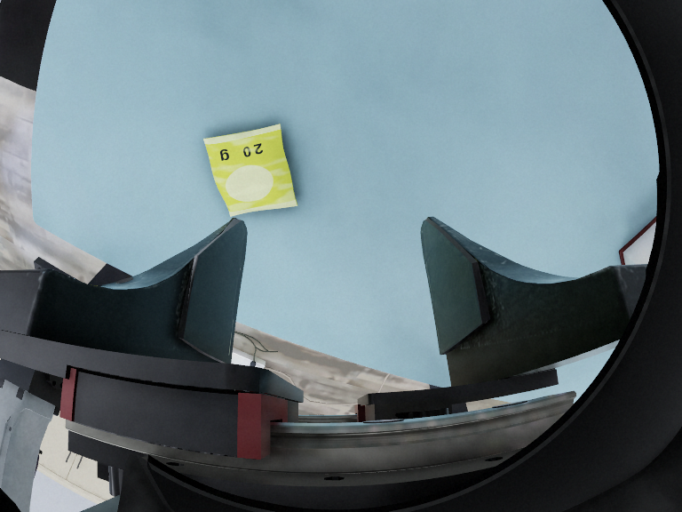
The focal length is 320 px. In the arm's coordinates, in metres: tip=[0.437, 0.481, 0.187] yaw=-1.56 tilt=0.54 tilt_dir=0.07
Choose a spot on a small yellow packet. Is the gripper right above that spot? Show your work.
Small yellow packet: at (249, 177)
Going straight down, the gripper lands at: (337, 153)
Gap right in the image: about -0.067 m
Gap up in the image: about -0.011 m
Image right, in the arm's axes = (cos(yaw), sin(yaw)) = (cos(-1.56), sin(-1.56)) = (0.011, -1.000)
Image up, in the arm's axes = (-sin(yaw), cos(yaw)) = (1.000, 0.011)
Move = gap right * image right + gap up * image up = -0.067 * (0.011, -1.000) + (-0.011) * (1.000, 0.011) = (-0.012, 0.067) m
New position = tip + move = (0.437, 0.481) + (-0.012, 0.067) = (0.425, 0.548) m
Distance to move = sqrt((-0.012)^2 + 0.067^2) = 0.068 m
Lined up (within 0.02 m)? 0.068 >= 0.02, so no
